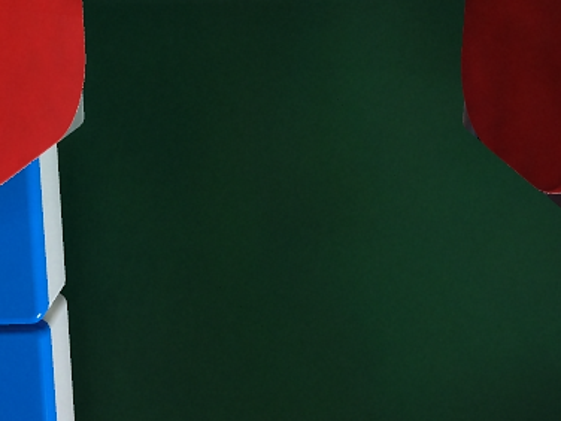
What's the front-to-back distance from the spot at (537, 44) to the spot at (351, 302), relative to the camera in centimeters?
10.4

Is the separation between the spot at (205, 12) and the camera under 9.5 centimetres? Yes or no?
No.

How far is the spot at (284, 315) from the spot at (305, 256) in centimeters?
1.3

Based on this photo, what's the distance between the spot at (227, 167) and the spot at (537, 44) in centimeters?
10.5

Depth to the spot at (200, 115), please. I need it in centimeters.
21.1

